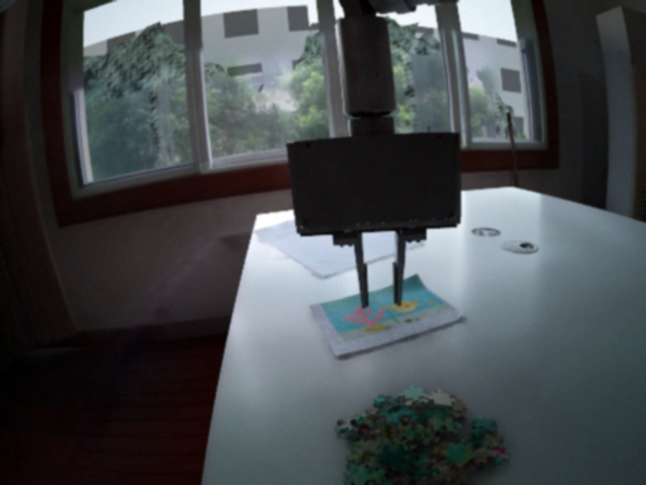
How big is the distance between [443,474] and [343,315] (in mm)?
216

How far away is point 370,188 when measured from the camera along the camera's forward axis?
0.916ft

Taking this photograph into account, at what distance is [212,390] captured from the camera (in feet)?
4.131

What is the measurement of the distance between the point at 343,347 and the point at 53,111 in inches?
72.77

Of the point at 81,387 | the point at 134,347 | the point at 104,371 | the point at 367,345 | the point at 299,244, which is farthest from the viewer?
the point at 134,347

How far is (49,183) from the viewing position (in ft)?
4.265

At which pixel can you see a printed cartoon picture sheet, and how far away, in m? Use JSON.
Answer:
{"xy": [375, 318], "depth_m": 0.334}

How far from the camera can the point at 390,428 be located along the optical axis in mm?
182

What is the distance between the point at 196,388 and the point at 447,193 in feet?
4.532

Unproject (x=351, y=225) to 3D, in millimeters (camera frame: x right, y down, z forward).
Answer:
(25, -15, 291)

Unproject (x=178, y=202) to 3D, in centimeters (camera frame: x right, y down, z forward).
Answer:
(-69.7, -19.2, 147.7)

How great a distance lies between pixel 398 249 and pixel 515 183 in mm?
1847

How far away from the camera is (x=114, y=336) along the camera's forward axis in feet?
5.205

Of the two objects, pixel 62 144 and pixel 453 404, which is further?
pixel 62 144

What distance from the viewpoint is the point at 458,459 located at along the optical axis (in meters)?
0.150

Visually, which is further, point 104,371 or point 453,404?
point 104,371

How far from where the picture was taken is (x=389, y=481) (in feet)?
0.490

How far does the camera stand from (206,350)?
5.115 ft
